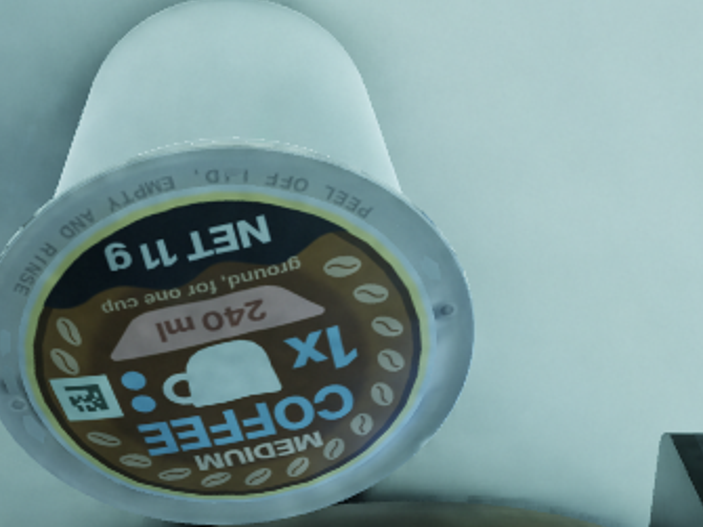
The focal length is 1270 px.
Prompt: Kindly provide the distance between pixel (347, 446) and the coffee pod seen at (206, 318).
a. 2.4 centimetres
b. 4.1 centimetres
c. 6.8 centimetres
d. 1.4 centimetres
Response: a

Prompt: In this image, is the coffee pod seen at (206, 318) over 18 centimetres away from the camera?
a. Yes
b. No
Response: b

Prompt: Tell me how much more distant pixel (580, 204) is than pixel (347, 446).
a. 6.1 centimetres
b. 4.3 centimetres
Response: b

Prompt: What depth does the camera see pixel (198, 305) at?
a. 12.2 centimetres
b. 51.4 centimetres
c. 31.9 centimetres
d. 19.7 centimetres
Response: a

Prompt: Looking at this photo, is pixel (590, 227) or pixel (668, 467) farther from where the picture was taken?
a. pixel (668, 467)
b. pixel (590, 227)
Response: b

